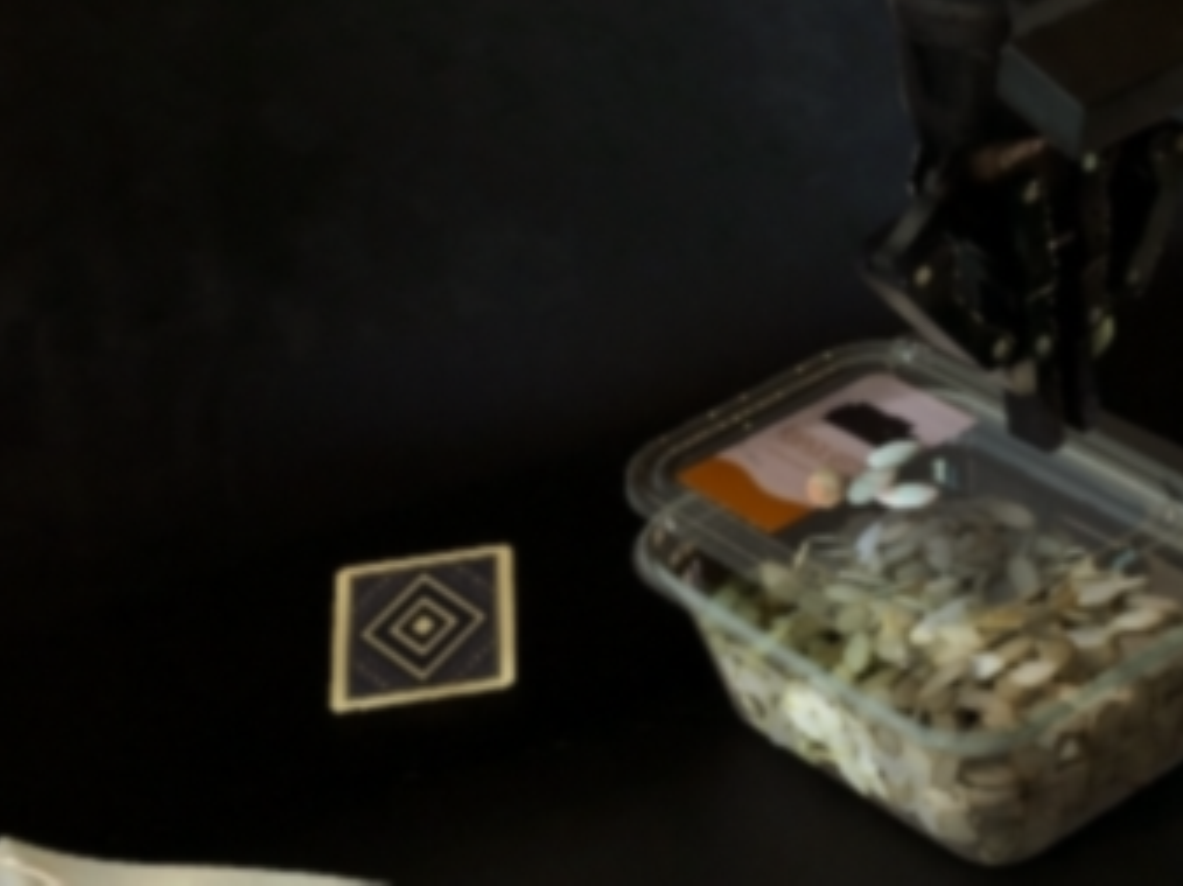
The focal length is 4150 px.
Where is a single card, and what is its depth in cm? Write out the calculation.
Position in the image: (386, 639)
Opposite edges: (333, 641), (513, 614)
Size in pixels = √((513 - 333)² + (641 - 614)²) = 182 px
True size ≈ 6.4 cm
Depth = focal length × true size / size in pixels = 4150 × 6.4 / 182 = 145.9 cm
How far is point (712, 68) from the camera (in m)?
1.829
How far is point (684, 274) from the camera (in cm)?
166.6
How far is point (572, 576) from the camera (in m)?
1.479
